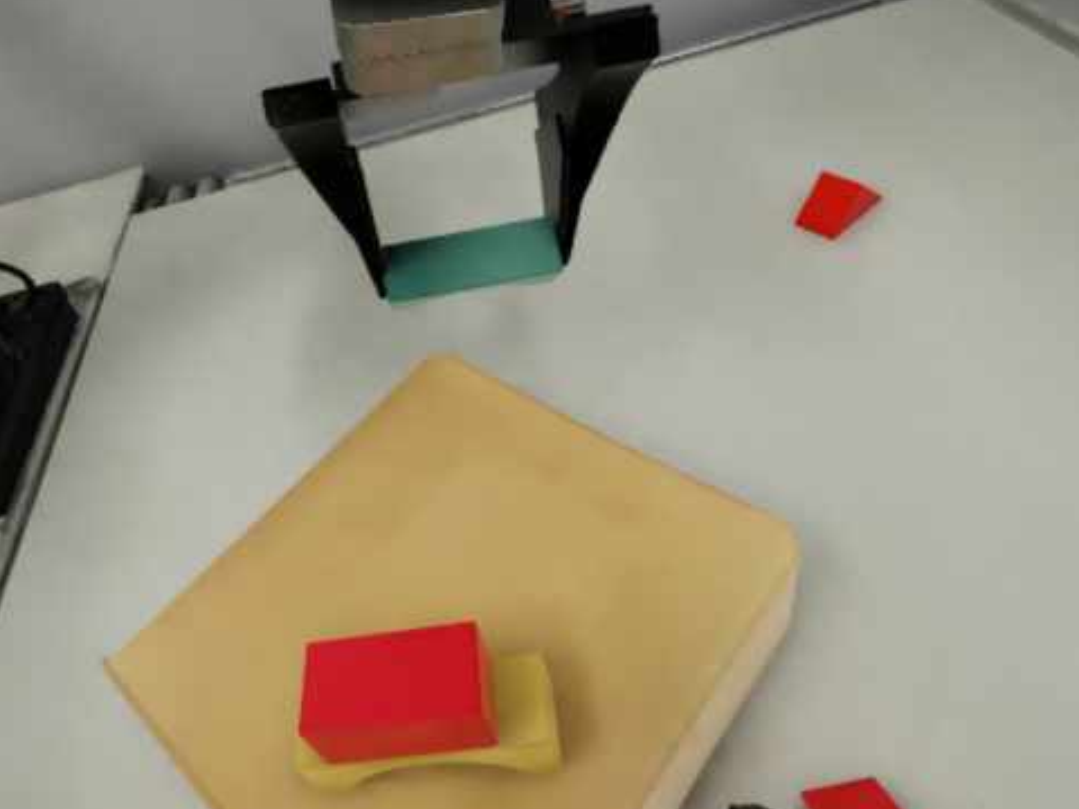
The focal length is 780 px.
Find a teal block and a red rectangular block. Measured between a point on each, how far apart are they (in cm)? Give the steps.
Teal block: pixel (515, 255), depth ≈ 32.8 cm
Red rectangular block: pixel (394, 691), depth ≈ 20.9 cm
Gap in the image plane ≈ 13.3 cm
Depth gap = 32.8 - 20.9 = 11.9 cm
Straight-line distance = sqrt(gap in the image plane^2 + depth gap^2) = sqrt(13.3^2 + 11.9^2) = 17.8 cm
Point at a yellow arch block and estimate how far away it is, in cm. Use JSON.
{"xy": [531, 717], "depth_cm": 21.9}
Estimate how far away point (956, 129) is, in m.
0.489
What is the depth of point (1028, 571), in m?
0.297
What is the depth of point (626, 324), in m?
0.440
